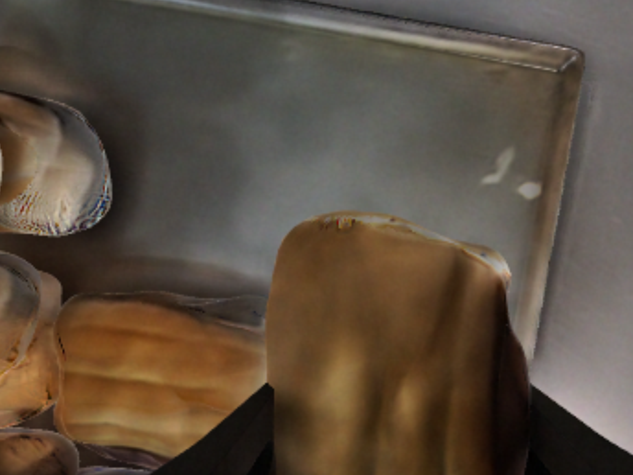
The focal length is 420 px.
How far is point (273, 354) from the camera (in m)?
0.102
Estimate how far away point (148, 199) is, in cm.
22.6
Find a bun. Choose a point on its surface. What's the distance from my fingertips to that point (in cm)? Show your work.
Where the fingertips would meet: at (391, 395), depth ≈ 11.0 cm
Bun: at (438, 361), depth ≈ 9.3 cm
Forward = object depth − fingertip depth = 9.3 − 11.0 = -1.7 cm
Right of the fingertips ≈ 1.0 cm
Down from the fingertips ≈ -1.3 cm
Total distance = √(forward² + right² + down²) = √((-1.7)² + 1.0² + (-1.3)²) = 2.4 cm
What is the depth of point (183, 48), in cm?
22.7
